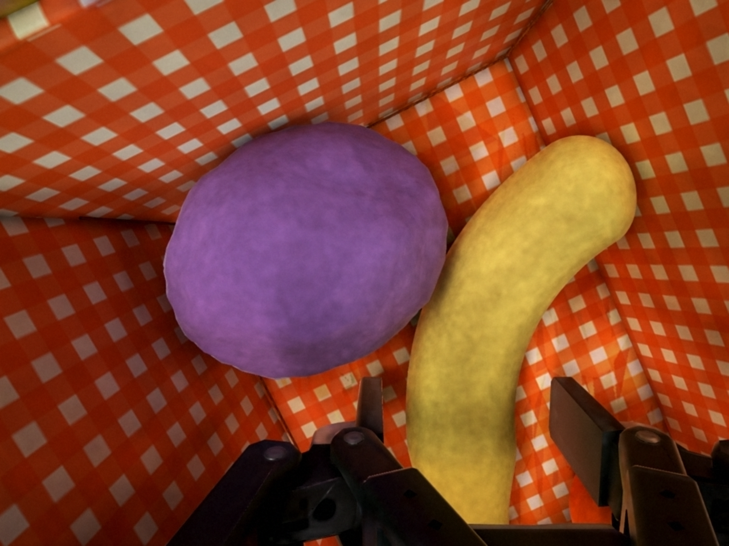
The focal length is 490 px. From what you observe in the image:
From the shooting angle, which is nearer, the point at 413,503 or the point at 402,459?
the point at 413,503

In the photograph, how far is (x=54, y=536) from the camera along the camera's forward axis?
0.304 ft

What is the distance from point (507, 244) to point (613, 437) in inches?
2.21

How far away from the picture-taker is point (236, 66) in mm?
95

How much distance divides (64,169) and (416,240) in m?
0.079

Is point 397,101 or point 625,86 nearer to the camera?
point 625,86

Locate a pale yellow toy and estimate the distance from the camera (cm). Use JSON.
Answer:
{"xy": [582, 183], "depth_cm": 12.4}

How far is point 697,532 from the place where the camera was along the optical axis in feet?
0.261

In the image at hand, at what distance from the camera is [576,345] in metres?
0.178

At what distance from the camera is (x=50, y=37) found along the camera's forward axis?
0.068m

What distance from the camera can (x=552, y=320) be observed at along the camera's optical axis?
176 mm

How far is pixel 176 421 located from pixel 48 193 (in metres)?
0.065

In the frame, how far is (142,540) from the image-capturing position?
0.109 meters

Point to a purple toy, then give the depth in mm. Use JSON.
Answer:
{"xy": [353, 214], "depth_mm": 114}

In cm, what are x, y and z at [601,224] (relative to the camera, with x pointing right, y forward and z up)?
(6.1, 12.6, 1.2)

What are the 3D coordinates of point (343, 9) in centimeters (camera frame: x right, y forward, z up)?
(-0.4, 9.3, 5.0)

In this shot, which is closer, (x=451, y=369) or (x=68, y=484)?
(x=68, y=484)

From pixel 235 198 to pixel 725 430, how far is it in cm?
16.6

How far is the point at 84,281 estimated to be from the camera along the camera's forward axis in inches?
4.81
